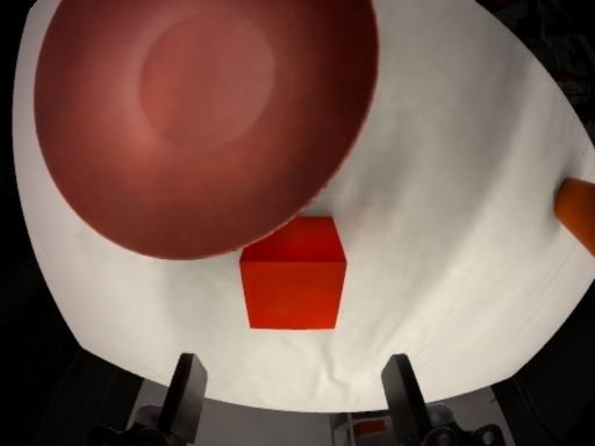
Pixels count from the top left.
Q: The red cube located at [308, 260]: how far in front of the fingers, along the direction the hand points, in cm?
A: 3.4 cm
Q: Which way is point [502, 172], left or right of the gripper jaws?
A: right
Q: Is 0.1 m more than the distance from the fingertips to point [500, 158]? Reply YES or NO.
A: NO
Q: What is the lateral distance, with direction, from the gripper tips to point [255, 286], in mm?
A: left 22 mm
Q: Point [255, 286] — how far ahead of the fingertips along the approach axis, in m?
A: 0.031 m
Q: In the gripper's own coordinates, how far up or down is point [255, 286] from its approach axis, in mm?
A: up 10 mm
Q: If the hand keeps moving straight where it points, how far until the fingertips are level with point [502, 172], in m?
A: 0.088 m
